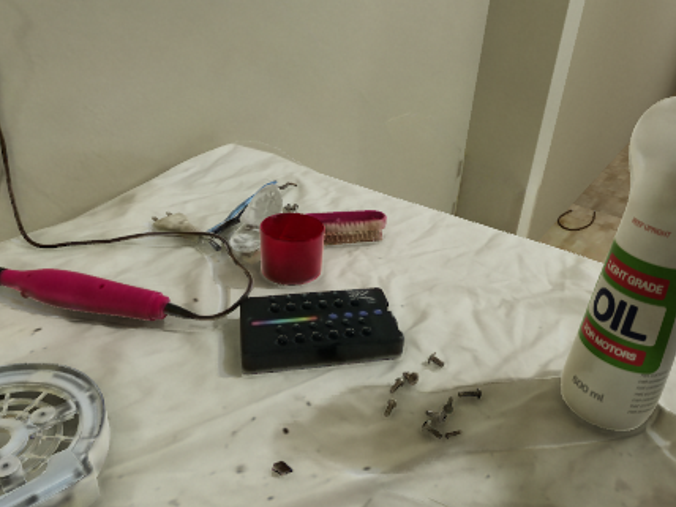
> Report the point-to-point distance between the white round motor grille seen at x=71, y=495 and the black rectangular box seen at x=292, y=318. Give it in cm.
17.8 centimeters
> Could you tell me how far apart the white bottle seen at x=615, y=384 and the red cup seen at x=291, y=236 really are? Give it in cm.
30.3 centimeters
> From the camera, how far is the spot at x=157, y=37? Give it in cm.
63.6 centimeters
> For my depth test, please say which of the spot at x=171, y=188 and the white round motor grille seen at x=71, y=495 is the farther object.
The spot at x=171, y=188
